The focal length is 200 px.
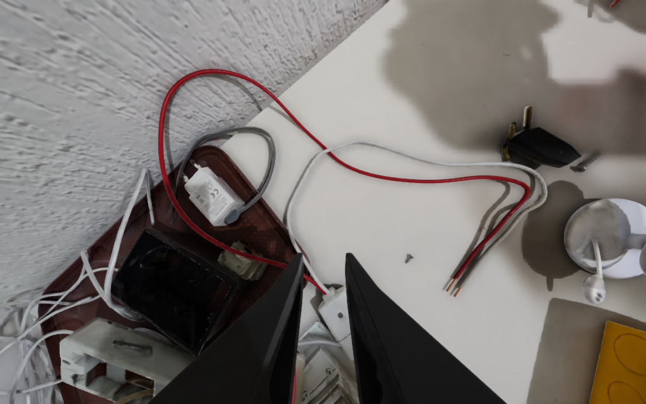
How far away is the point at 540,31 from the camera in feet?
0.618

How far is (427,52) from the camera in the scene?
0.201 metres

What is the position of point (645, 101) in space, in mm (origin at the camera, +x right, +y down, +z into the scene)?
(276, -86, 172)

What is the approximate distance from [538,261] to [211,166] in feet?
1.062

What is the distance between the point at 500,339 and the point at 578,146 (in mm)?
181

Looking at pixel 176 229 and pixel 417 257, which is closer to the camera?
pixel 417 257

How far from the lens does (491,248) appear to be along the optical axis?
17.2 centimetres

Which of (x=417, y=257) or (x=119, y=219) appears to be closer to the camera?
(x=417, y=257)

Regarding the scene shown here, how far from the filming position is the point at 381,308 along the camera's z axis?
6.2 cm

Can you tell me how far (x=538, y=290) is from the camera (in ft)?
0.560

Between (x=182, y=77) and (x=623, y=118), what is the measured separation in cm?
37.4

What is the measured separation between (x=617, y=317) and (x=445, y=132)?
202mm

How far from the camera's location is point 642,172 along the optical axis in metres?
0.168

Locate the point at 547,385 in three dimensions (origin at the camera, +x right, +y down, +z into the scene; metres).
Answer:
(0.183, 0.150, 0.164)

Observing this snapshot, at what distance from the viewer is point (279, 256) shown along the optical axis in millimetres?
201

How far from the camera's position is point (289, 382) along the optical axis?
76 mm

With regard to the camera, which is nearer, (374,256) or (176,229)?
(374,256)
